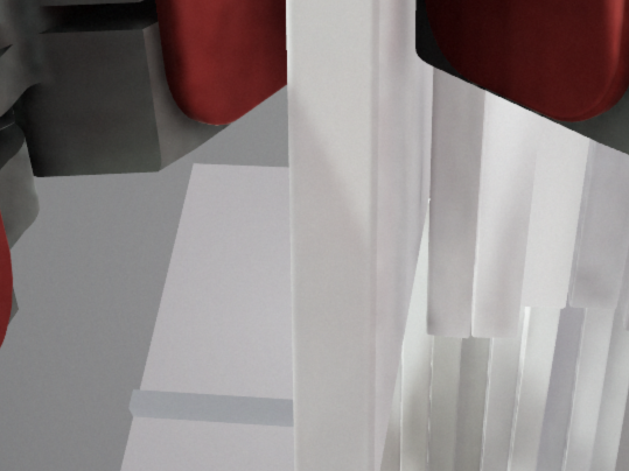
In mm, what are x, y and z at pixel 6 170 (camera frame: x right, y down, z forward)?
(-29, -6, 94)

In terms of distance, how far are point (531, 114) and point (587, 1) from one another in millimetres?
68

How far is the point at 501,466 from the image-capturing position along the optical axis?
34.3cm

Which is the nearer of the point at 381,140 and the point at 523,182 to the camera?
the point at 381,140

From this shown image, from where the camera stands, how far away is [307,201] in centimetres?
10.1

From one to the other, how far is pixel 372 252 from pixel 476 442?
255 mm

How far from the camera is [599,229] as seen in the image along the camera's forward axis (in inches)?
7.04

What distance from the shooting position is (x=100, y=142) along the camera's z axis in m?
0.10

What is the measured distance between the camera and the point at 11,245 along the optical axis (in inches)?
3.76

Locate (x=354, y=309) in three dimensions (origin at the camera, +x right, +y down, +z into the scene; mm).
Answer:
(4, 8, 105)

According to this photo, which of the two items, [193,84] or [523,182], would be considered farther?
[523,182]

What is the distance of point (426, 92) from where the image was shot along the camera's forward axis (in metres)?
0.19

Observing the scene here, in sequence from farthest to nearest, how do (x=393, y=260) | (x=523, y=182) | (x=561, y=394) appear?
(x=561, y=394)
(x=523, y=182)
(x=393, y=260)

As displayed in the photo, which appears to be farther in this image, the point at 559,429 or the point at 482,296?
the point at 559,429

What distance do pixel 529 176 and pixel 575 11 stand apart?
2.97 inches

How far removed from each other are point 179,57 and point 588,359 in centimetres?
24.2

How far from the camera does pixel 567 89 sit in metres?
0.10

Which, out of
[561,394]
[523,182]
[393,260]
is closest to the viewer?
[393,260]

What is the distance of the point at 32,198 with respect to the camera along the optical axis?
9.9 centimetres

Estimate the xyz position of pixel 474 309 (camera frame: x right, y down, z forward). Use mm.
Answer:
(32, 15, 194)

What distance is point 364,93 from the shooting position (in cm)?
9.7

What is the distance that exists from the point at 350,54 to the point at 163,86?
20 millimetres

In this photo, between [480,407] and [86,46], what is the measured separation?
26.0cm
